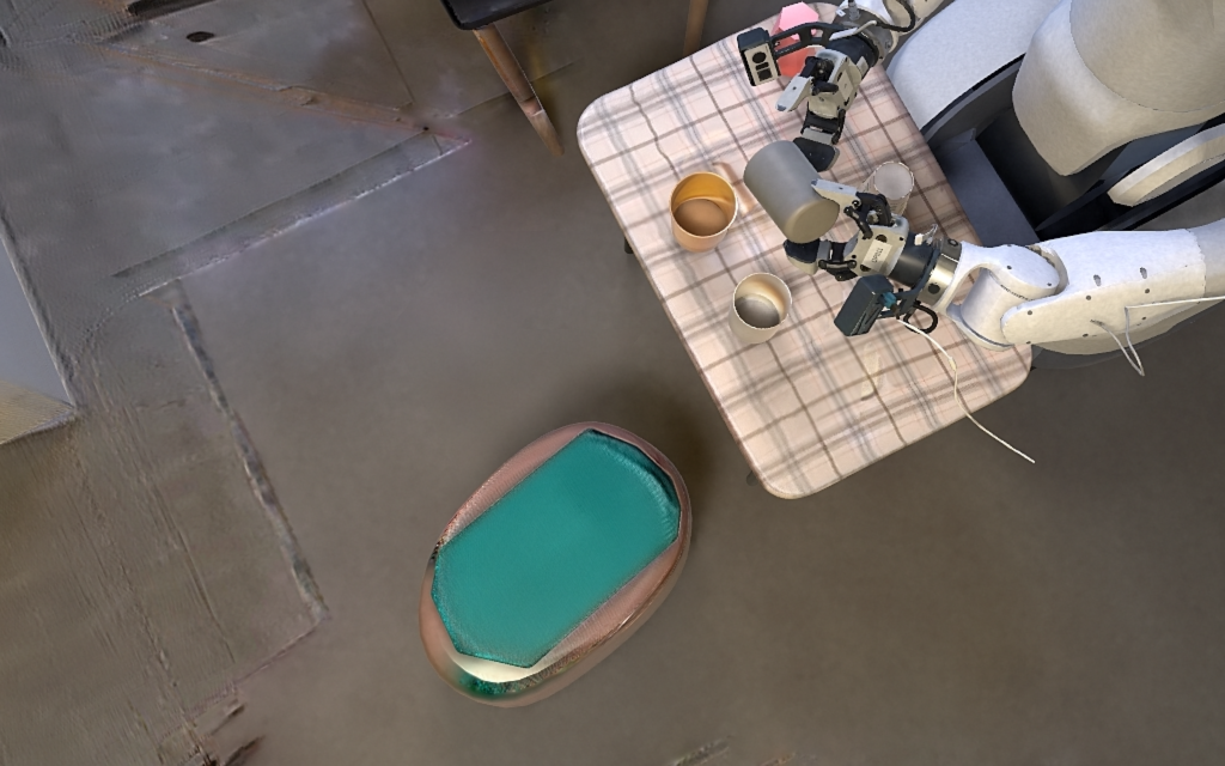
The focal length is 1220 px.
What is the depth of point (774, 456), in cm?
158.0
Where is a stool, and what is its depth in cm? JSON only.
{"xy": [525, 687], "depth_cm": 158.2}
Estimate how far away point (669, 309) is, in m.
1.62
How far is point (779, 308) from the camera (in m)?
1.59
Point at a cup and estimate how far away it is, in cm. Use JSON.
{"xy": [769, 165], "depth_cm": 135.1}
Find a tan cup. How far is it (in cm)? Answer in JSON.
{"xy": [692, 210], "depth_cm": 163.9}
